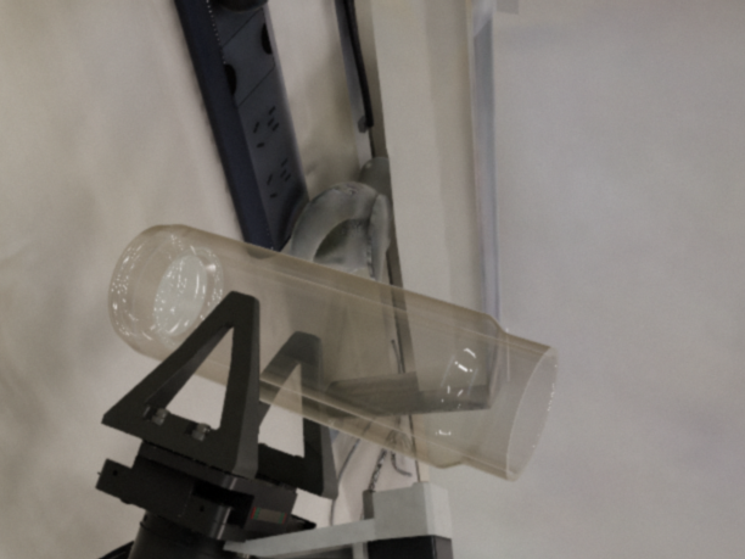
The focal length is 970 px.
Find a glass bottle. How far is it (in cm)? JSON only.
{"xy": [492, 385], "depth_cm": 37.7}
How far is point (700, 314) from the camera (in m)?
0.51
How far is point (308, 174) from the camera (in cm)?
69.0
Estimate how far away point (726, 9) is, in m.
0.39
